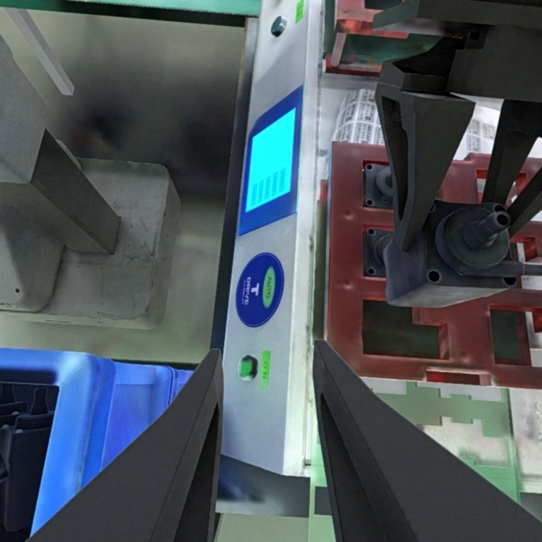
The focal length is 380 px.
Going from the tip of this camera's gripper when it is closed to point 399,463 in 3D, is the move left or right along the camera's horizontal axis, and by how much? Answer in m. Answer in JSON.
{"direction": "right", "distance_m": 0.020}

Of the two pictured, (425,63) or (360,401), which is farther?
(425,63)

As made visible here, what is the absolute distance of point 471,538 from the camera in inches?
1.75

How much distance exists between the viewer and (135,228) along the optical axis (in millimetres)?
1130

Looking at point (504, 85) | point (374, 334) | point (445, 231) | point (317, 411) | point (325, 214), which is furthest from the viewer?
point (325, 214)

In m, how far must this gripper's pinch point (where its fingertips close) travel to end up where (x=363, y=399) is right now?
0.043

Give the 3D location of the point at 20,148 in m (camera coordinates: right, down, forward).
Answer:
(-0.420, -0.206, 0.634)

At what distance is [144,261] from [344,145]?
0.886 m

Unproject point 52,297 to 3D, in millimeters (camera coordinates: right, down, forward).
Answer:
(-614, 74, 1062)

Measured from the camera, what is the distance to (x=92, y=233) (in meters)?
0.967

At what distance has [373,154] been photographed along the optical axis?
0.335 m

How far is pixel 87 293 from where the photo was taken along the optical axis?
3.507ft

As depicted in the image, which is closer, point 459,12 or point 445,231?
point 459,12

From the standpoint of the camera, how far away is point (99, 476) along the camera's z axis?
2.34 inches

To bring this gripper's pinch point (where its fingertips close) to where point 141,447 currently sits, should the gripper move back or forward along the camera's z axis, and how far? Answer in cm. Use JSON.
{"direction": "back", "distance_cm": 4.7}

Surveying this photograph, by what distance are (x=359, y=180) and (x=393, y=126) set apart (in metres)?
0.144

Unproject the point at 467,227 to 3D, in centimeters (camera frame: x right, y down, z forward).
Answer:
(8.6, -1.9, 16.6)

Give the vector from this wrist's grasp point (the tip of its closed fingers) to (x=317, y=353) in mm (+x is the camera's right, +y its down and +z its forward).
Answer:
(14, -4, -10)

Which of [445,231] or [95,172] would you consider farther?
[95,172]

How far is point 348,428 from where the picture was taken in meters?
0.073

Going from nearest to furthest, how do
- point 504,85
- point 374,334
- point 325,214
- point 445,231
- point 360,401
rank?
1. point 360,401
2. point 504,85
3. point 445,231
4. point 374,334
5. point 325,214

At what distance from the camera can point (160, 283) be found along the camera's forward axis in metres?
1.168

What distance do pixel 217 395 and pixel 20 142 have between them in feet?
2.341

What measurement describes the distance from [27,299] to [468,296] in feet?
3.497

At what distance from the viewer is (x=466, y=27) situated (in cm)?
13.5

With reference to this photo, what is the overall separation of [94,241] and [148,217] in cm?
19.3

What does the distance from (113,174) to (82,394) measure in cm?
113.5
